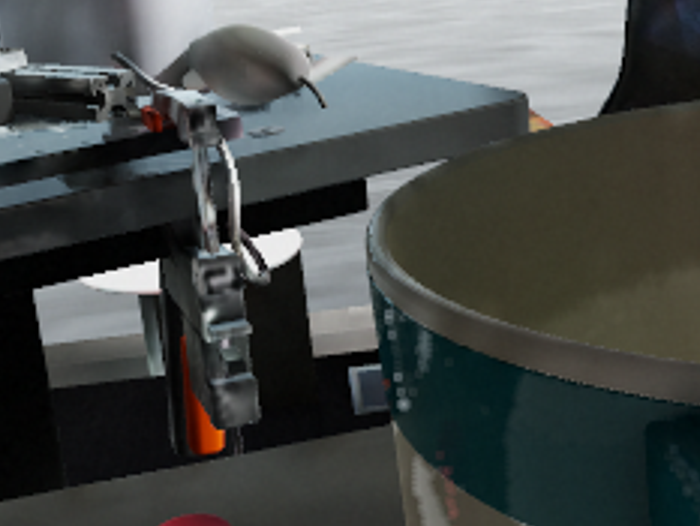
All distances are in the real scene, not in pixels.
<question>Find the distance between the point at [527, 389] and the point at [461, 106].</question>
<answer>23.2 inches</answer>
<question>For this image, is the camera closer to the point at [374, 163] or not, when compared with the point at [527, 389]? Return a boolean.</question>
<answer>False</answer>
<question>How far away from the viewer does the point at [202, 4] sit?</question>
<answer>31.3 inches</answer>
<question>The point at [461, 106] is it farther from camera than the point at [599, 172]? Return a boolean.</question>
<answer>True</answer>
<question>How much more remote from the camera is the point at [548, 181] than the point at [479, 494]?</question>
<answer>2.9 inches</answer>
